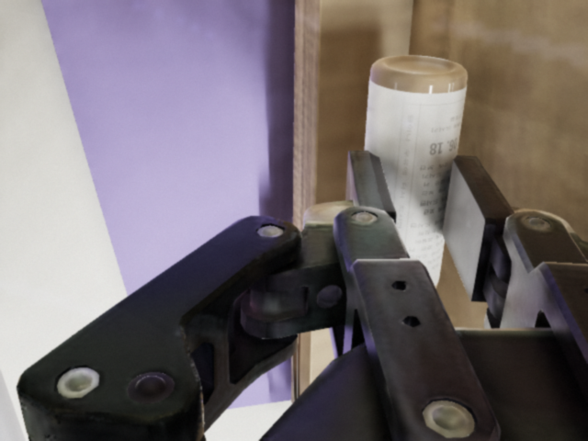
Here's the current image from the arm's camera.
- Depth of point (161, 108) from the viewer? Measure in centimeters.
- approximately 23.3 centimeters
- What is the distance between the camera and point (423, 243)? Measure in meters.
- approximately 0.168 meters
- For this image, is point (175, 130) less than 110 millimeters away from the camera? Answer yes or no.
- no
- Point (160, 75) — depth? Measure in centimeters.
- approximately 22.7 centimeters
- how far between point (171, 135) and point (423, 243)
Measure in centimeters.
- approximately 11.2 centimeters
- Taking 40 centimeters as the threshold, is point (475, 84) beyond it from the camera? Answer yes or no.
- no
